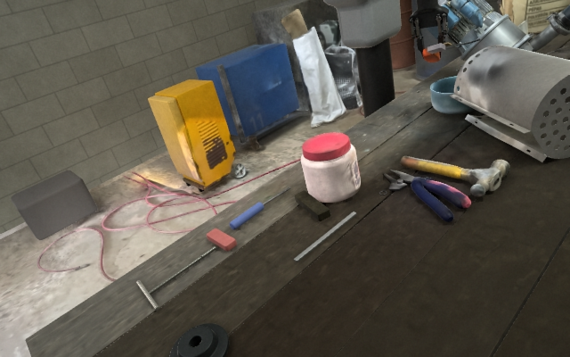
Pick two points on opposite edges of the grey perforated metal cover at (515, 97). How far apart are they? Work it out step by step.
Real size: about 19.6 cm
Edge pixels: (505, 142), (526, 50)
Size in the image = sqrt((526 - 505)^2 + (142 - 50)^2) = 94 px
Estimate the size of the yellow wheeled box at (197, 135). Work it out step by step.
Real size: about 75.0 cm
Edge pixels: (177, 83), (216, 182)
Size in the image = sqrt((216 - 177)^2 + (182 - 83)^2) = 106 px
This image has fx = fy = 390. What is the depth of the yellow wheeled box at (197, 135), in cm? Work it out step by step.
Depth = focal length * real size / size in the image = 390 * 75.0 / 106 = 275.9 cm
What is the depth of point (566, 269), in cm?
53.6
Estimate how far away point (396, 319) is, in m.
0.530
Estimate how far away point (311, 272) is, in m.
0.646
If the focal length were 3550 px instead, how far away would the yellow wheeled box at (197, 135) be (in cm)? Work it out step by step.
Depth = focal length * real size / size in the image = 3550 * 75.0 / 106 = 2511.8 cm
